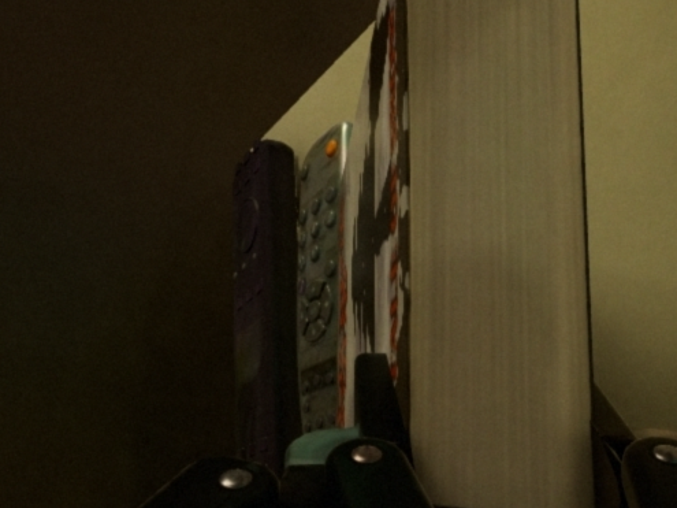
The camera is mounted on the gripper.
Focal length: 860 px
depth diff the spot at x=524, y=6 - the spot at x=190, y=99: -18 inches
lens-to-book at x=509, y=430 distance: 5 inches
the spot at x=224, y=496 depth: 4 inches
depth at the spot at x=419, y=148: 6 inches
